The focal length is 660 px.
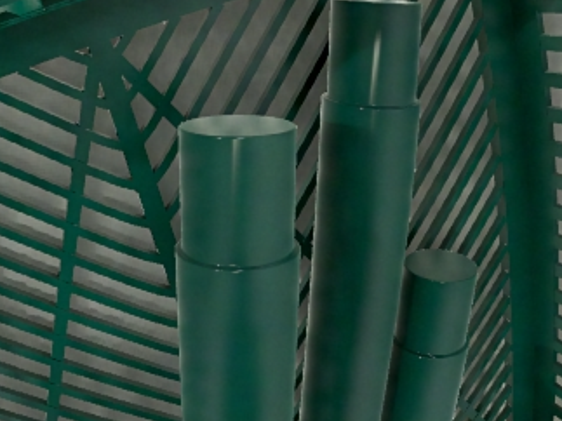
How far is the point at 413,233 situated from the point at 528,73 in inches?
1.98

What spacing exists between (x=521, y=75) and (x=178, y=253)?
0.10 meters

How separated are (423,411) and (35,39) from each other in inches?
4.92

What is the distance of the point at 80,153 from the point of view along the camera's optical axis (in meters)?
0.13

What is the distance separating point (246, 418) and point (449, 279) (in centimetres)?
6.4

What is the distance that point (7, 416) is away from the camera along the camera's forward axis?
144 mm

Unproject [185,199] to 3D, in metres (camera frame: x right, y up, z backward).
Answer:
(-0.015, 0.002, -0.100)

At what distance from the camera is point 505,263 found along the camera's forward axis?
0.18m

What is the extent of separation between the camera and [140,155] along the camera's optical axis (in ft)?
0.44

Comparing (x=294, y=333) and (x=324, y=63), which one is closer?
(x=294, y=333)

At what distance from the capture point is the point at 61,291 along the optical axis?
0.453ft

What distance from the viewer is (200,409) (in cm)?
10.8

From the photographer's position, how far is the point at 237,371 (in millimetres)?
104

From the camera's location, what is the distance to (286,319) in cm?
10.5

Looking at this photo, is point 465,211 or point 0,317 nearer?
point 0,317

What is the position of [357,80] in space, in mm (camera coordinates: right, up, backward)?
(15, 25, -124)
